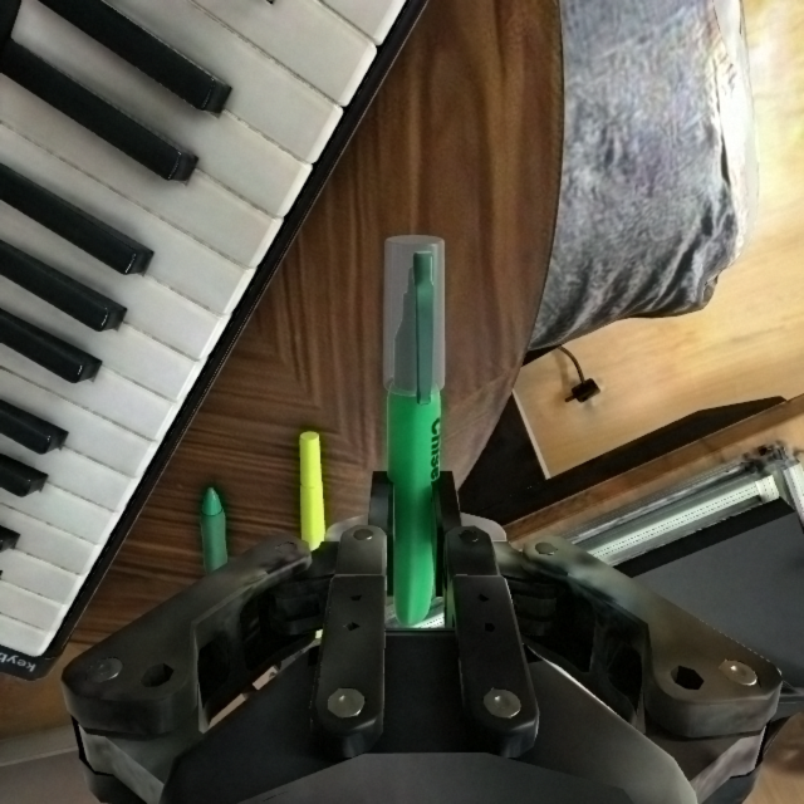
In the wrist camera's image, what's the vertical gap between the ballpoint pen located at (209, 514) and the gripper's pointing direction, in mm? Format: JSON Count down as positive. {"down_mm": 42}
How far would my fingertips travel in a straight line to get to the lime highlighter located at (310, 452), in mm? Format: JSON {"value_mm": 74}
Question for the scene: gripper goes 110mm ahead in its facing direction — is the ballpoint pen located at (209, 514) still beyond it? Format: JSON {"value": false}
